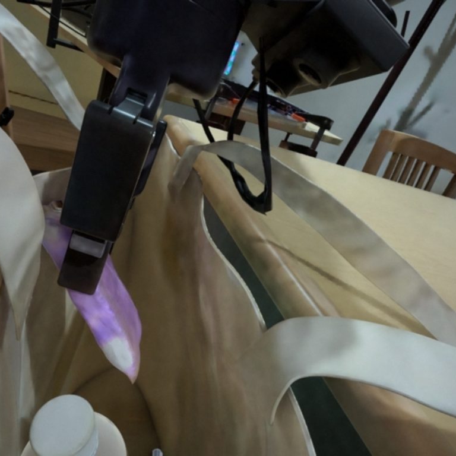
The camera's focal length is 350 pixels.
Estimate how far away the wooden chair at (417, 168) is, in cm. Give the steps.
Actual size ≈ 15.3 cm
Edge pixels: (413, 185), (426, 140)
Size in pixels = sqrt((426 - 413)^2 + (185 - 140)^2) = 47 px
Depth = focal length * actual size / size in pixels = 350 * 15.3 / 47 = 113.9 cm
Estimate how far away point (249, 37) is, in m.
0.22
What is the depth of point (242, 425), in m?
0.20
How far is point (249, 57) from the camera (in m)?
0.84
